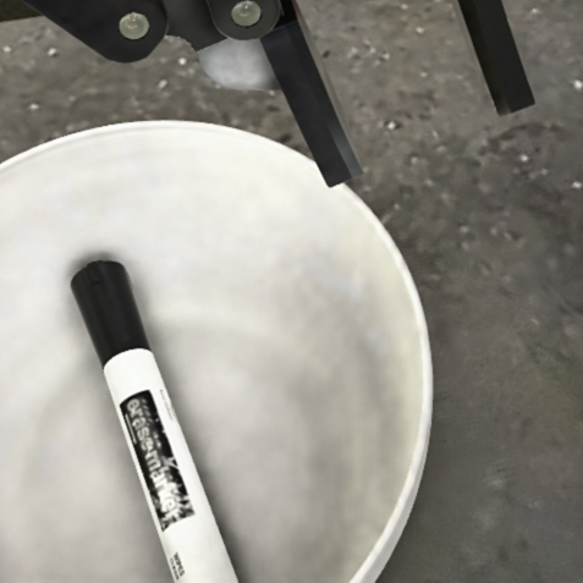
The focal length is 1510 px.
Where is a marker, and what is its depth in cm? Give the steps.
Pixel: (193, 561)
Endpoints: (140, 482), (193, 462)
Apparent size = sqrt((193 - 140)^2 + (482 - 462)^2) = 57 px
True size ≈ 1.6 cm
Distance from the camera = focal length * true size / apparent size = 1510 * 1.6 / 57 = 42.4 cm
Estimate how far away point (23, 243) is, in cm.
46.3
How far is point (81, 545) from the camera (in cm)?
44.4
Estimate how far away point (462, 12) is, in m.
0.27
